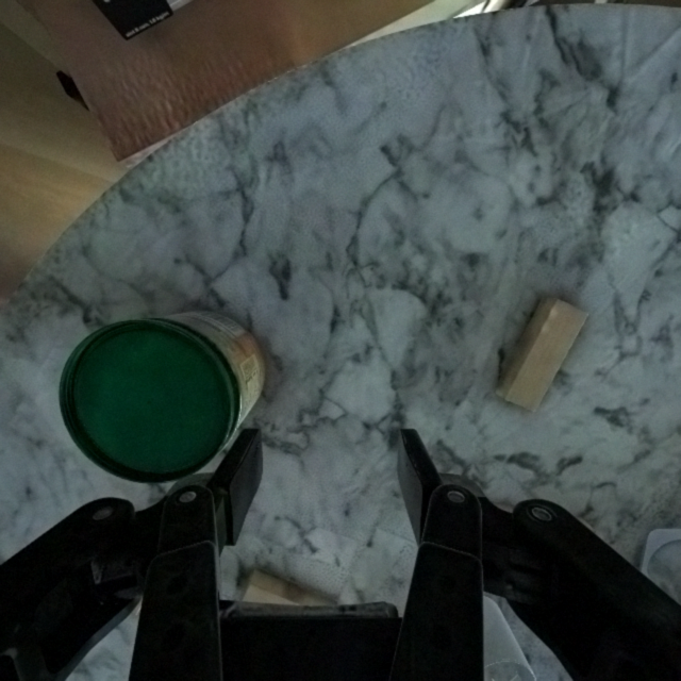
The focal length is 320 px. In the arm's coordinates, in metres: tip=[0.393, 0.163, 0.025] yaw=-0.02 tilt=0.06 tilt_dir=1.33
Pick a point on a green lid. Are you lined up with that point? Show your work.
Green lid: pixel (170, 417)
Spot straight below the gripper: (332, 377)
Gap right in the image ≈ -0.083 m
Gap up in the image ≈ -0.003 m
Image right, in the arm's axes = (cos(yaw), sin(yaw)) = (cos(-0.02), sin(-0.02)) = (1.000, -0.020)
Image up, in the arm's axes = (-sin(yaw), cos(yaw)) = (0.020, 1.000)
Move = gap right · image right + gap up · image up = -0.083 · (1.000, -0.020) + (-0.003) · (0.020, 1.000) = (-0.083, -0.001) m
Goal = tip + move = (0.393, 0.163) + (-0.083, -0.001) = (0.310, 0.162) m
Length of the move = √((-0.083)² + (-0.001)²) = 0.083 m
Lined up (within 0.02 m)? 0.083 ≥ 0.02, so no
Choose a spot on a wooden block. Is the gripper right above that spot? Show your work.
Wooden block: pixel (545, 341)
Spot straight below the gripper: (332, 377)
Gap right in the image ≈ 0.142 m
Gap up in the image ≈ 0.030 m
Image right, in the arm's axes = (cos(yaw), sin(yaw)) = (cos(-0.02), sin(-0.02)) = (1.000, -0.020)
Image up, in the arm's axes = (-sin(yaw), cos(yaw)) = (0.020, 1.000)
Move = gap right · image right + gap up · image up = 0.142 · (1.000, -0.020) + 0.030 · (0.020, 1.000) = (0.143, 0.027) m
Goal = tip + move = (0.393, 0.163) + (0.143, 0.027) = (0.536, 0.190) m
Length of the move = √(0.143² + 0.027²) = 0.146 m
Lined up (within 0.02 m)? 0.146 ≥ 0.02, so no
